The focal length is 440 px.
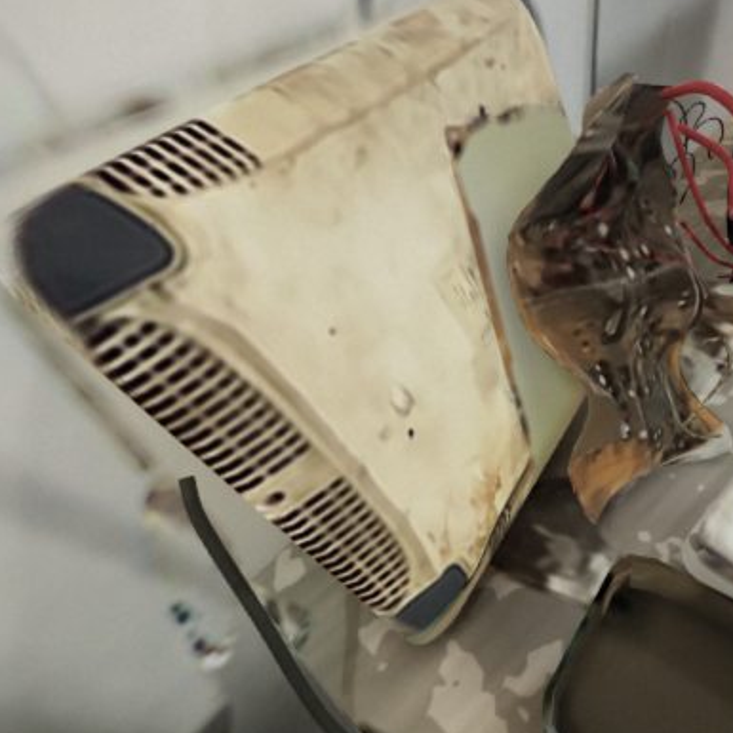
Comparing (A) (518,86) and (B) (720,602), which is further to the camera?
(A) (518,86)

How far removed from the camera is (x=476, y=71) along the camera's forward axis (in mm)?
262

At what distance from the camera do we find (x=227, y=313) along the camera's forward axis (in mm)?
186

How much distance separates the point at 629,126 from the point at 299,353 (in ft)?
0.89

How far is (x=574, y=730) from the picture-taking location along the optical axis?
16.6cm

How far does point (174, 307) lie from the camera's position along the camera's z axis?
17.9 centimetres

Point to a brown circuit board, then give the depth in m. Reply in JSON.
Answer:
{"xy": [602, 292], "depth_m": 0.258}

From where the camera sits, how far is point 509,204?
0.906ft

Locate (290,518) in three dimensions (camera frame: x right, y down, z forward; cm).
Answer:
(-3.5, 7.4, 20.9)

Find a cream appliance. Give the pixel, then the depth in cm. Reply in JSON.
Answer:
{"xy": [368, 442], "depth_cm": 21.4}

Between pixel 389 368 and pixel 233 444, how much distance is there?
0.268 feet

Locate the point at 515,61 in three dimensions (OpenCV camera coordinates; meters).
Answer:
(0.097, -0.193, 0.280)

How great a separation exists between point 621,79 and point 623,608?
0.845 feet

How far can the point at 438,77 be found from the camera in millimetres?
247

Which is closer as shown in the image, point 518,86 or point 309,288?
point 309,288

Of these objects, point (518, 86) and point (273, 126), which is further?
point (518, 86)

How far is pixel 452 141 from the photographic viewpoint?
0.25 m

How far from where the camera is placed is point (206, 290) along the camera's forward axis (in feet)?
0.60
